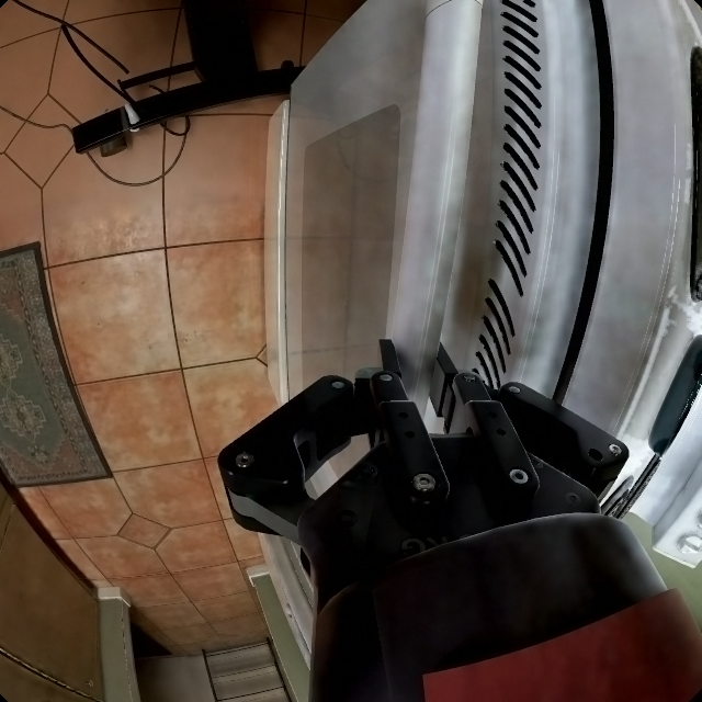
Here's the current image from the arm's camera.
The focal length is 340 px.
The distance from the camera to the cabinet door located at <58, 592> comes out to 28.6 inches.
Taking depth into account, the cabinet door located at <58, 592> and the point at <646, 391> are 68.3 inches apart.
The actual distance between the point at <700, 294> and the point at <204, 443> is close to 47.7 inches.
